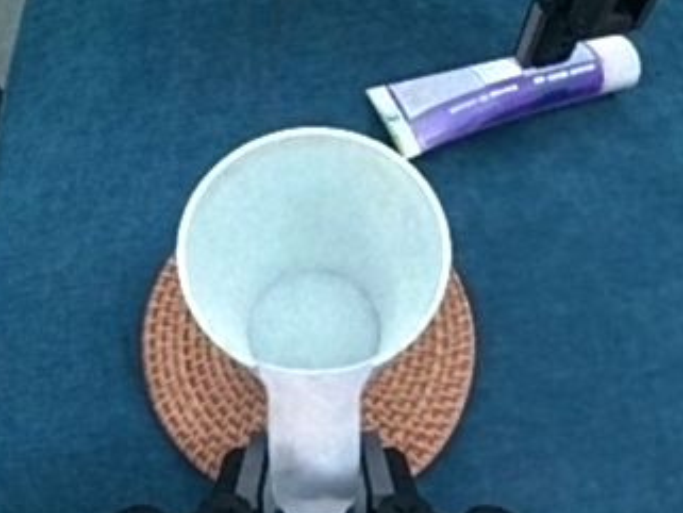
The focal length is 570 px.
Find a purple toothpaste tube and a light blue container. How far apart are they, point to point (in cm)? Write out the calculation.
Purple toothpaste tube: pixel (458, 107), depth ~ 27.7 cm
Light blue container: pixel (324, 286), depth ~ 26.2 cm
Offset in the image plane ~ 12.0 cm
Depth offset = 27.7 - 26.2 = 1.5 cm
Total distance = sqrt(offset in the image plane**2 + depth offset**2) = sqrt(12.0**2 + 1.5**2) = 12.1 cm
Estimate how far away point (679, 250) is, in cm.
28.2
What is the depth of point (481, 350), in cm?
26.6
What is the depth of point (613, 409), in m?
0.259
